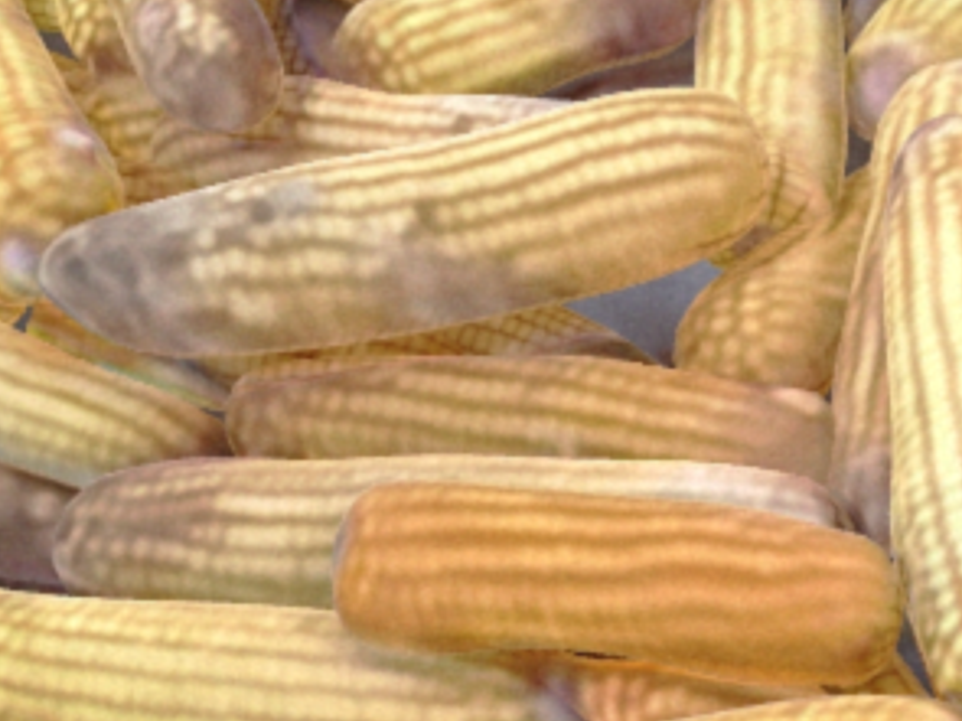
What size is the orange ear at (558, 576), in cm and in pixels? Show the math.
Physical size ≈ 13.5 cm
Edge pixels: (332, 559), (902, 604)
Size in the image = √((902 − 332)² + (604 − 559)²) = 572 px
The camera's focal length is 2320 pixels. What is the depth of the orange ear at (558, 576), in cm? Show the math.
Distance from the camera = focal length × physical size / size in the image = 2320 × 13.5 / 572 = 54.8 cm
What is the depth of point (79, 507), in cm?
60.6
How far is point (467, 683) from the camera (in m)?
0.558
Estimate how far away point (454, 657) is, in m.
0.562
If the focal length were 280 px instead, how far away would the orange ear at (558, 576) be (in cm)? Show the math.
Distance from the camera = focal length × physical size / size in the image = 280 × 13.5 / 572 = 6.6 cm
